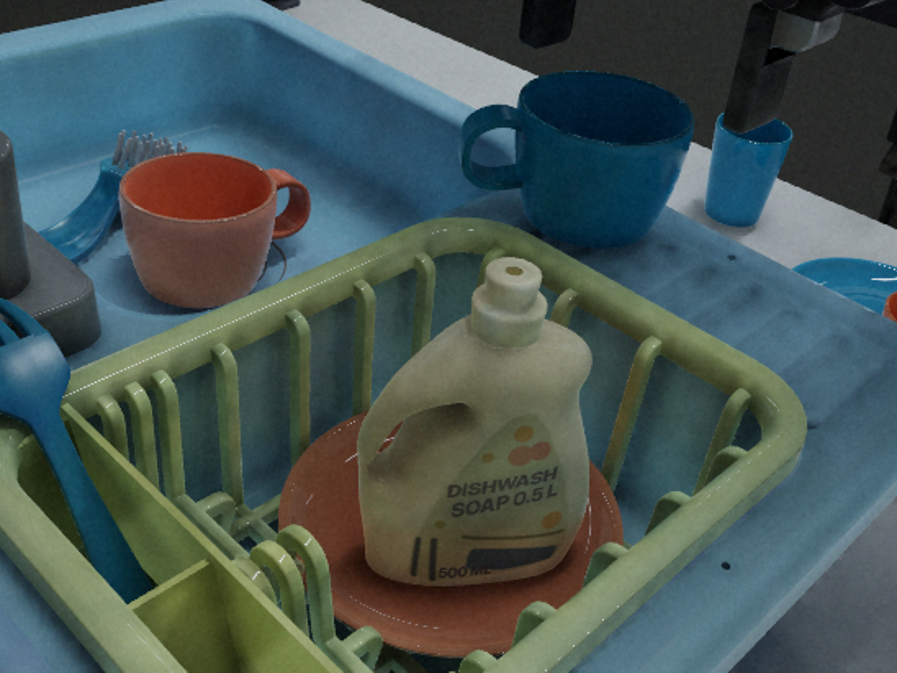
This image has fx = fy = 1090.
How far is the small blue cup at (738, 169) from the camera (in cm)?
56.9
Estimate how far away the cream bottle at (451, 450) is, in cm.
28.4
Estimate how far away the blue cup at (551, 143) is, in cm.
35.0
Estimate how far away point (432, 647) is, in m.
0.275
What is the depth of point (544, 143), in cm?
33.9
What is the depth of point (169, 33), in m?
0.497
